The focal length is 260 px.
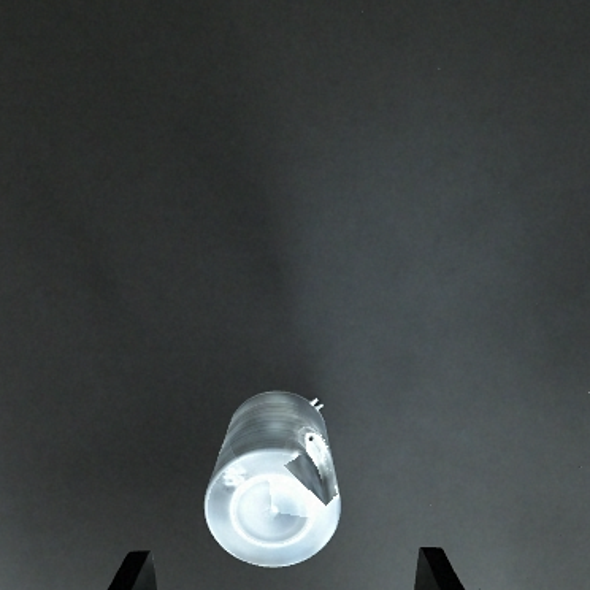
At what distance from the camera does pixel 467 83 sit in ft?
0.45

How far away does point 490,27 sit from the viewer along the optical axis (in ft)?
0.45

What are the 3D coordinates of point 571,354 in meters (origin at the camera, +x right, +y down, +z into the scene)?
(0.158, 0.036, 0.152)

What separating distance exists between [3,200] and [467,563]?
35.3 centimetres

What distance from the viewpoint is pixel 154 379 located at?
14.7 cm

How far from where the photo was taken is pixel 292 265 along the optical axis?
0.14 metres

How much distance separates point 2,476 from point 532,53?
37.6cm

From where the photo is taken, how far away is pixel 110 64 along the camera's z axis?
0.13 m

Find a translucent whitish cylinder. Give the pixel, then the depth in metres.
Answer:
(289, 521), 0.102 metres

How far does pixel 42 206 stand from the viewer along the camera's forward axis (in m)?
0.14

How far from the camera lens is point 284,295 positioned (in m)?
0.14

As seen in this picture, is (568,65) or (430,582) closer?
(430,582)

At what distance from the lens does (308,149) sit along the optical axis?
0.14 m

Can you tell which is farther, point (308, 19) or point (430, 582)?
point (308, 19)

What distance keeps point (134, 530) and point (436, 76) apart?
0.31 metres

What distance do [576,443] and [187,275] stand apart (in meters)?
0.25

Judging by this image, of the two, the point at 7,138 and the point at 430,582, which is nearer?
the point at 430,582

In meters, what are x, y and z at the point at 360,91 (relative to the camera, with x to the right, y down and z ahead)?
(0.032, -0.098, 0.137)
